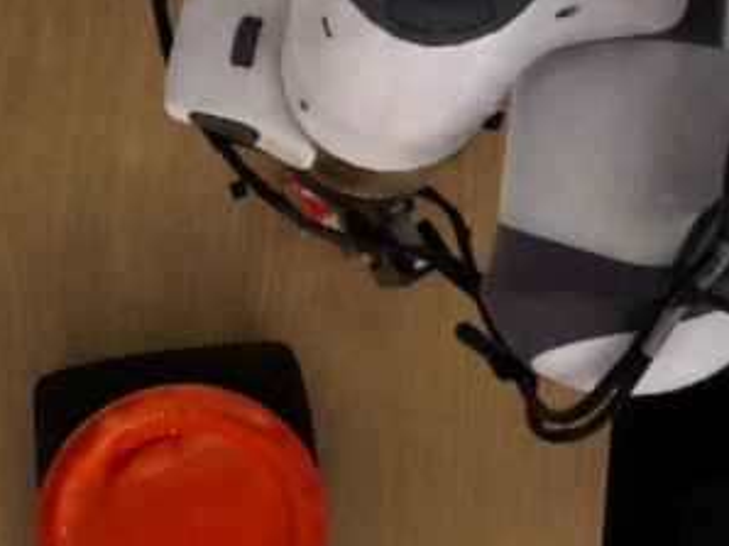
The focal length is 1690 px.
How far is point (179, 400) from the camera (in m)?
0.82
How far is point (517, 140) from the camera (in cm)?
60.9
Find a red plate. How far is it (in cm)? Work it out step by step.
Pixel: (138, 517)
Edge pixels: (34, 528), (329, 528)
Apparent size = 329 - 34 = 295 px
True size ~ 14.2 cm
Distance = focal length * true size / apparent size = 1690 * 14.2 / 295 = 81.3 cm
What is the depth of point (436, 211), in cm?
92.3
